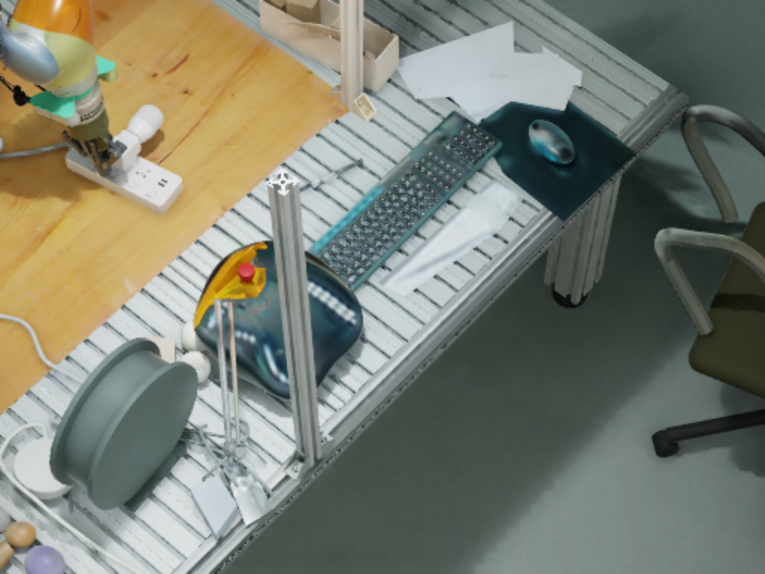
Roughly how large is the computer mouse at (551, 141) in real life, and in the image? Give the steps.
True size: about 10.4 cm
Edge pixels: (532, 122), (571, 161)
Size in pixels = sqrt((571 - 532)^2 + (161 - 122)^2) = 55 px
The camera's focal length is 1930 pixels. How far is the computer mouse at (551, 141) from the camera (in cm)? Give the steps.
Distance = focal length * true size / size in pixels = 1930 * 10.4 / 55 = 364.9 cm
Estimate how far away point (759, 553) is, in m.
3.907
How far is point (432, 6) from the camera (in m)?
3.695
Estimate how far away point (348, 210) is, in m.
3.417
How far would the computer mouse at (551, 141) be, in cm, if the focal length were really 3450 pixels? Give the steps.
Distance = focal length * true size / size in pixels = 3450 * 10.4 / 55 = 652.4 cm
